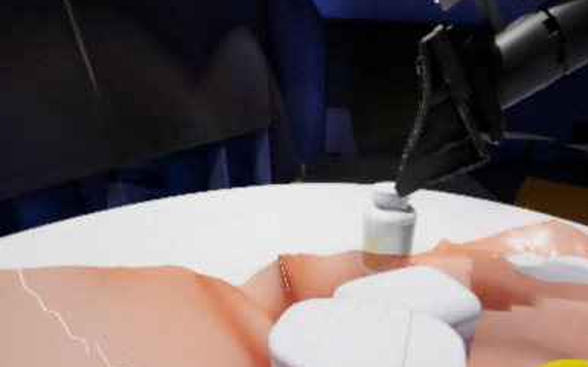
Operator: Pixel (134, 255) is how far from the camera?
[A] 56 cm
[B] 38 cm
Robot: B
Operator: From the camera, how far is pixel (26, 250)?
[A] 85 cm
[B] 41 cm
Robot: B
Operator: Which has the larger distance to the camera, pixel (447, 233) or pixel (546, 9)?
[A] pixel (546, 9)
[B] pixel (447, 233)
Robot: B
